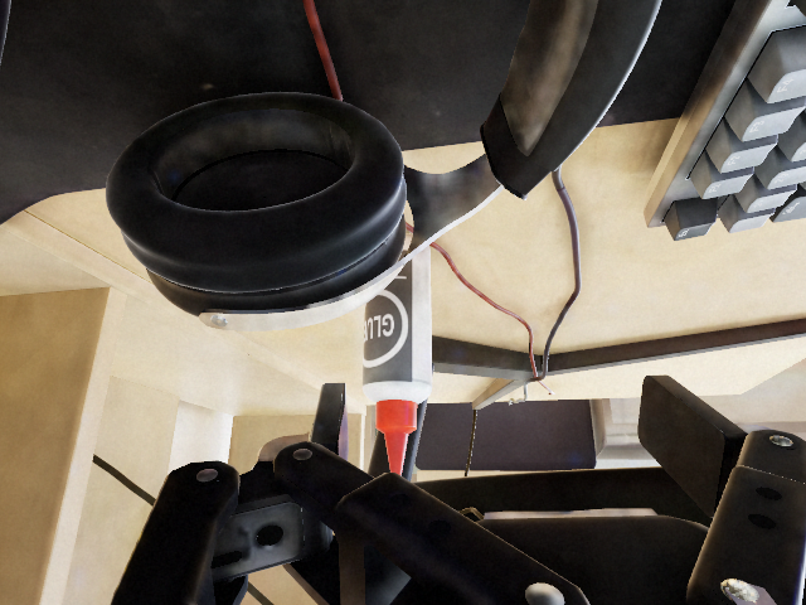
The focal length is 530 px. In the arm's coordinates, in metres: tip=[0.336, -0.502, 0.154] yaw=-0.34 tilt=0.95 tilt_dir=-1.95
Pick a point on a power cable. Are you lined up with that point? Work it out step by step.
Power cable: at (147, 498)
Where the gripper would land if lowered straight down: (476, 212)
Gap right in the image ≈ -0.235 m
Gap up in the image ≈ -0.321 m
Image right, in the arm's axes = (cos(yaw), sin(yaw)) = (cos(-0.34), sin(-0.34)) = (0.943, -0.333)
Image up, in the arm's axes = (-sin(yaw), cos(yaw)) = (0.333, 0.943)
Move = gap right * image right + gap up * image up = -0.235 * (0.943, -0.333) + (-0.321) * (0.333, 0.943) = (-0.328, -0.224) m
Target = tip + move = (0.336, -0.502) + (-0.328, -0.224) = (0.008, -0.726) m
Distance to move = sqrt((-0.328)^2 + (-0.224)^2) = 0.397 m
Lined up (within 0.02 m)? 0.397 >= 0.02, so no
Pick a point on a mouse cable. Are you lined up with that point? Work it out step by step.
Mouse cable: at (321, 46)
Where the gripper would land if lowered straight down: (476, 212)
Gap right in the image ≈ -0.056 m
Gap up in the image ≈ 0.021 m
Image right, in the arm's axes = (cos(yaw), sin(yaw)) = (cos(-0.34), sin(-0.34)) = (0.943, -0.333)
Image up, in the arm's axes = (-sin(yaw), cos(yaw)) = (0.333, 0.943)
Move = gap right * image right + gap up * image up = -0.056 * (0.943, -0.333) + 0.021 * (0.333, 0.943) = (-0.046, 0.038) m
Target = tip + move = (0.336, -0.502) + (-0.046, 0.038) = (0.290, -0.464) m
Distance to move = sqrt((-0.046)^2 + 0.038^2) = 0.060 m
Lined up (within 0.02 m)? 0.060 >= 0.02, so no
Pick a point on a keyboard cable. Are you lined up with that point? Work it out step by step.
Keyboard cable: at (577, 259)
Where the gripper would land if lowered straight down: (476, 212)
Gap right in the image ≈ 0.094 m
Gap up in the image ≈ -0.155 m
Image right, in the arm's axes = (cos(yaw), sin(yaw)) = (cos(-0.34), sin(-0.34)) = (0.943, -0.333)
Image up, in the arm's axes = (-sin(yaw), cos(yaw)) = (0.333, 0.943)
Move = gap right * image right + gap up * image up = 0.094 * (0.943, -0.333) + (-0.155) * (0.333, 0.943) = (0.037, -0.177) m
Target = tip + move = (0.336, -0.502) + (0.037, -0.177) = (0.373, -0.679) m
Distance to move = sqrt(0.037^2 + (-0.177)^2) = 0.181 m
Lined up (within 0.02 m)? 0.181 >= 0.02, so no
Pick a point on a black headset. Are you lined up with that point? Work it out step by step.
Black headset: at (299, 207)
Where the gripper would land if lowered straight down: (476, 212)
Gap right in the image ≈ -0.059 m
Gap up in the image ≈ 0.027 m
Image right, in the arm's axes = (cos(yaw), sin(yaw)) = (cos(-0.34), sin(-0.34)) = (0.943, -0.333)
Image up, in the arm's axes = (-sin(yaw), cos(yaw)) = (0.333, 0.943)
Move = gap right * image right + gap up * image up = -0.059 * (0.943, -0.333) + 0.027 * (0.333, 0.943) = (-0.047, 0.045) m
Target = tip + move = (0.336, -0.502) + (-0.047, 0.045) = (0.289, -0.457) m
Distance to move = sqrt((-0.047)^2 + 0.045^2) = 0.065 m
Lined up (within 0.02 m)? 0.065 >= 0.02, so no
